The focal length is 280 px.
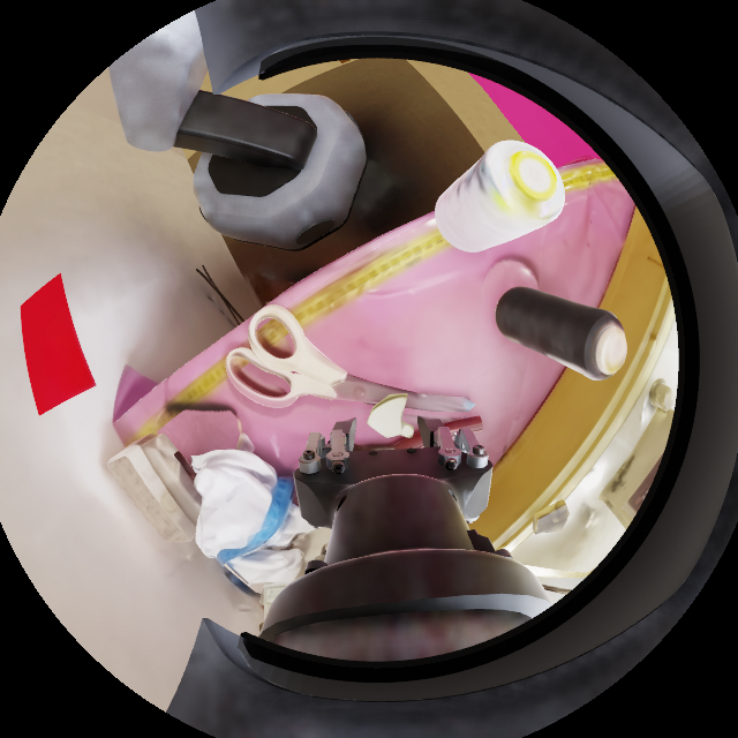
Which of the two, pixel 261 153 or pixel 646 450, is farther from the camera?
pixel 261 153

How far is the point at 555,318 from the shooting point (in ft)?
0.47

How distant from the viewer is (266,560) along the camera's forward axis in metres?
0.19

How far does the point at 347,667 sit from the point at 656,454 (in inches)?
10.72

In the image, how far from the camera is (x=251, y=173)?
57.0 cm

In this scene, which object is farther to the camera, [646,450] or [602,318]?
[646,450]

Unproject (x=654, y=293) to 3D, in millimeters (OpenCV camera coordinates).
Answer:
(235, -62, 132)

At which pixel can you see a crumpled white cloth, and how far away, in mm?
[250,487], 214 mm

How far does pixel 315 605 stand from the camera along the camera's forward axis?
0.03 m

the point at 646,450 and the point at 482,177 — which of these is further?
the point at 646,450

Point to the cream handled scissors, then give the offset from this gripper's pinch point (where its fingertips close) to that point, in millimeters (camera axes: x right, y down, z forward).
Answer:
(330, 379), offset (-47, -35, -7)

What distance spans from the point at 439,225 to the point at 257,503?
10.73 inches

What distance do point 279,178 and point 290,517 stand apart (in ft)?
2.45

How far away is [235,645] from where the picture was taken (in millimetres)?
9

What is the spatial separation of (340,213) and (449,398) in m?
0.73

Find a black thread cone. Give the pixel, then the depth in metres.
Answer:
(602,343), 0.110 metres

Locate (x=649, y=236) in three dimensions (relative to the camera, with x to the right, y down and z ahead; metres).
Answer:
(0.268, -0.126, 0.141)

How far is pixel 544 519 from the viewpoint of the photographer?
0.17 meters

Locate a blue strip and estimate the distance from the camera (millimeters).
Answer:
[286,490], 228 millimeters

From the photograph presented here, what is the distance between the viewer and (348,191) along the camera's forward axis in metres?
0.71

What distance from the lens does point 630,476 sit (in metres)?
0.15

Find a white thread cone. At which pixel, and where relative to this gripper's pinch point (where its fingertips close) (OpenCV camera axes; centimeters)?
[486, 218], offset (4.6, -12.2, -11.3)
